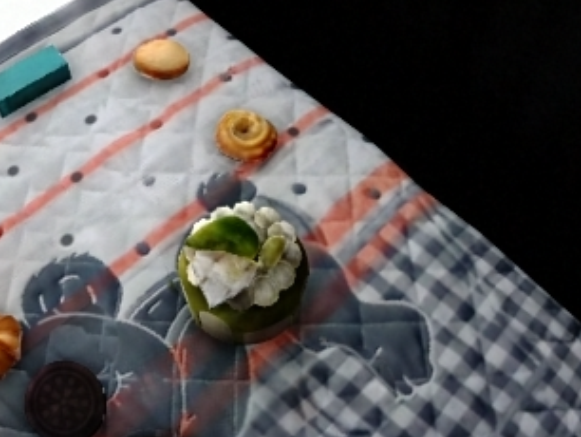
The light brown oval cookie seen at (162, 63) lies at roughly 41 cm from the camera.
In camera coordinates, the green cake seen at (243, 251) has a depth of 28 cm.
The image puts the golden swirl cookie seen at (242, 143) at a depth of 37 cm.
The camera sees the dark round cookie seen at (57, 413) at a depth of 28 cm.
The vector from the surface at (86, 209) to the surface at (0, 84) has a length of 12 cm.
